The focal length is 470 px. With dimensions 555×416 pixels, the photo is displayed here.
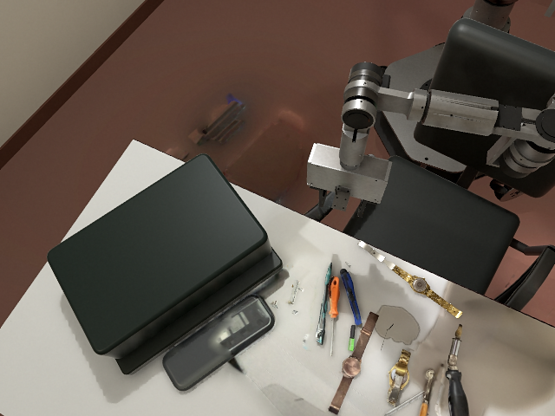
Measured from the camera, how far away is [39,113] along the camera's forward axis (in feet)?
7.17

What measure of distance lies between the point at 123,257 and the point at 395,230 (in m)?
0.81

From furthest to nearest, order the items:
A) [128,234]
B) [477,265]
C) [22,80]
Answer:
[22,80]
[477,265]
[128,234]

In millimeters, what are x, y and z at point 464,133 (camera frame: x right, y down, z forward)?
(519, -208, 1298)

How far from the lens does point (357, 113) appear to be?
26.77 inches

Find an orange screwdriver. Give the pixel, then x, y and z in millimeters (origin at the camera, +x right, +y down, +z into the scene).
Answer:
[334,282], at (127, 165, 1042)

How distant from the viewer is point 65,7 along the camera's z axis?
2.03m

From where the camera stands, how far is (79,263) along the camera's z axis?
99.4 centimetres

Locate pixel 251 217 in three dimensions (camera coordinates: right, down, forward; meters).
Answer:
(-0.057, 0.021, 1.002)

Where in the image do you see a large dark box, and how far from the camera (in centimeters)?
(168, 230), 100.7 centimeters

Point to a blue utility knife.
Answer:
[357, 316]

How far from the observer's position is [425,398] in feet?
3.12

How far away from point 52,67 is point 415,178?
5.559ft

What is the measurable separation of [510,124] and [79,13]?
202.7cm

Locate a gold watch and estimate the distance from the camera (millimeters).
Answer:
(419, 288), 1033 millimeters

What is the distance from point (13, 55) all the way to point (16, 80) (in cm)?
11.0

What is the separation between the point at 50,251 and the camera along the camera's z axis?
3.316ft

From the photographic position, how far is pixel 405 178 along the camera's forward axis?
147.5cm

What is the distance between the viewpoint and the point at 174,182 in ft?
3.45

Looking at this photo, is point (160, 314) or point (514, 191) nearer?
point (160, 314)

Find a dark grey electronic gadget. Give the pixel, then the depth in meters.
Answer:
(218,348), 1.013 meters

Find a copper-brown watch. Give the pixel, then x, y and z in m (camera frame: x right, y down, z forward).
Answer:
[349,366], at (0.151, 0.334, 0.987)

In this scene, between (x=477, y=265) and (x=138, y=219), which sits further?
(x=477, y=265)
